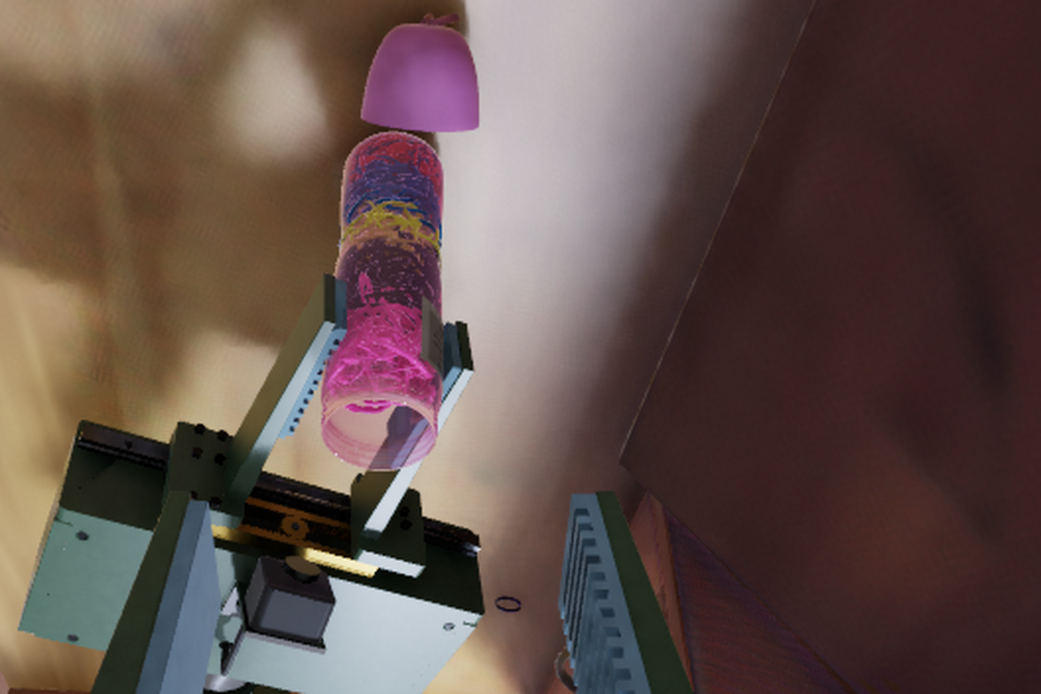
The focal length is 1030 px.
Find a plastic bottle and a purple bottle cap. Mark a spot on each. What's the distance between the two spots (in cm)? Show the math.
Plastic bottle: at (413, 300), depth ≈ 30.2 cm
Purple bottle cap: at (424, 75), depth ≈ 30.3 cm
Offset in the image plane ≈ 6.7 cm
Depth offset = 30.3 - 30.2 = 0.1 cm
Total distance = √(offset in the image plane² + depth offset²) = √(6.7² + 0.1²) = 6.7 cm
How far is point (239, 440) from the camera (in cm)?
34.1
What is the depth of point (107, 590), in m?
0.35
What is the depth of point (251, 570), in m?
0.35
